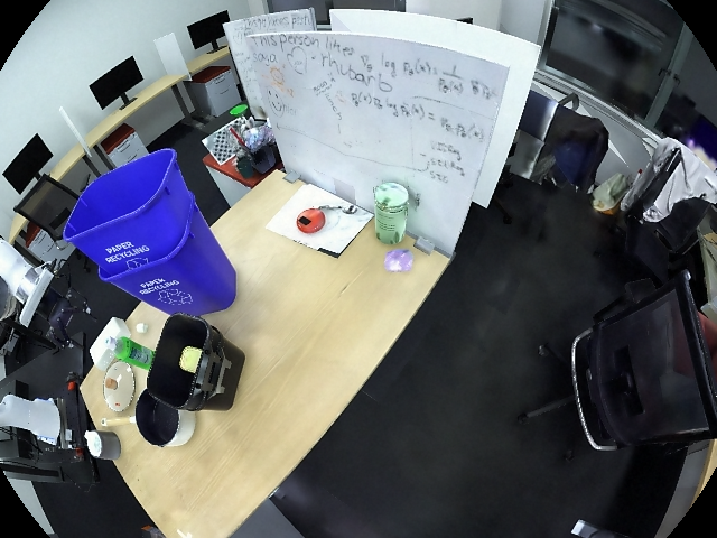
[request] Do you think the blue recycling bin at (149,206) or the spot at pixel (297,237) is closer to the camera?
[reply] The blue recycling bin at (149,206).
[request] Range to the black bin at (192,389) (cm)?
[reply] 42.3 cm.
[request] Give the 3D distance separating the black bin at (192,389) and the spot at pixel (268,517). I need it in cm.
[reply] 97.3 cm.
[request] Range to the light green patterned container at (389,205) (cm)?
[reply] 66.7 cm.
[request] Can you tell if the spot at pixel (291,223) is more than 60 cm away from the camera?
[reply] Yes.
